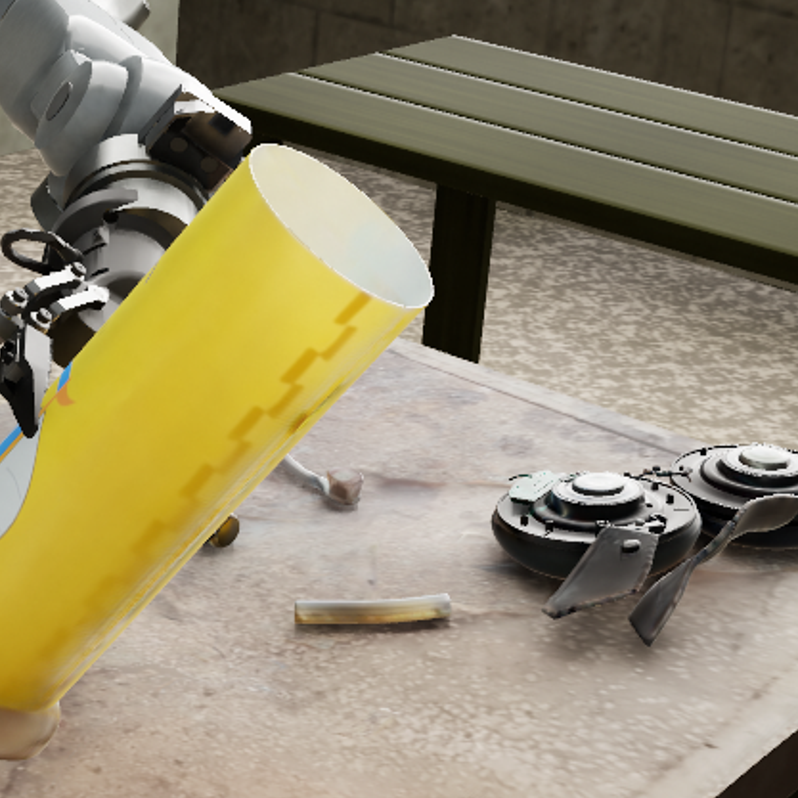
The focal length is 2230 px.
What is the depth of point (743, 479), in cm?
127.6
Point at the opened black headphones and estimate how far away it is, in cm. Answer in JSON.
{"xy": [582, 511], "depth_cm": 121.8}
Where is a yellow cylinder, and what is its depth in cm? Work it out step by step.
Pixel: (39, 607)
Endpoints: (52, 383), (217, 527)
Size in pixels = √((217 - 52)² + (527 - 383)²) = 219 px
Actual size ≈ 8.8 cm
Distance = focal length · actual size / size in pixels = 2230 · 8.8 / 219 = 89.6 cm
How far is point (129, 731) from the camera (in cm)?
104.4
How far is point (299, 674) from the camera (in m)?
1.115
